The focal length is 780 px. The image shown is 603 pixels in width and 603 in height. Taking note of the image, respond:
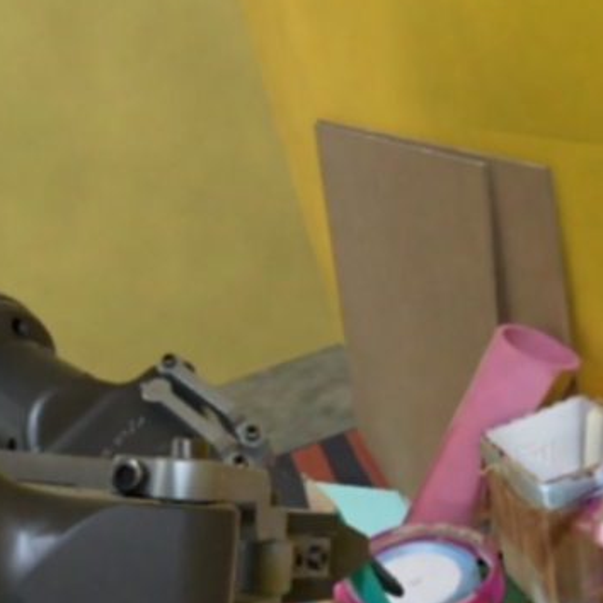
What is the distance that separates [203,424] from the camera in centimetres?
26.8

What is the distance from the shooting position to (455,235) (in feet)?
2.453

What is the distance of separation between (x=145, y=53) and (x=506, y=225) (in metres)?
1.299

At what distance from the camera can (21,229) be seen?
1.791 meters

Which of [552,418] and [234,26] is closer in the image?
[552,418]

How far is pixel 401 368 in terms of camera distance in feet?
3.453

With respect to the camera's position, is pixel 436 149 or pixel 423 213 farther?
pixel 423 213

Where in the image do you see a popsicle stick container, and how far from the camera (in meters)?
(598,528), 0.508 meters

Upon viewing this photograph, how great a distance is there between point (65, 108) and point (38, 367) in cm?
157.9

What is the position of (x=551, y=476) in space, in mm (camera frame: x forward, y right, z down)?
(583, 185, 131)

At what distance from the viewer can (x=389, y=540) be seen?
0.553 m

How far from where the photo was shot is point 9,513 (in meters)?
0.100

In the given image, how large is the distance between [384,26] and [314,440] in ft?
3.026

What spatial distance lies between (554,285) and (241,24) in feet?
4.449

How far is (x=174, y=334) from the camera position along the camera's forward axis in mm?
1923

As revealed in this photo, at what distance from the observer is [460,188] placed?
0.712 m

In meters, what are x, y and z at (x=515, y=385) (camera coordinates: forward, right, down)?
(0.574, 0.155, 0.062)
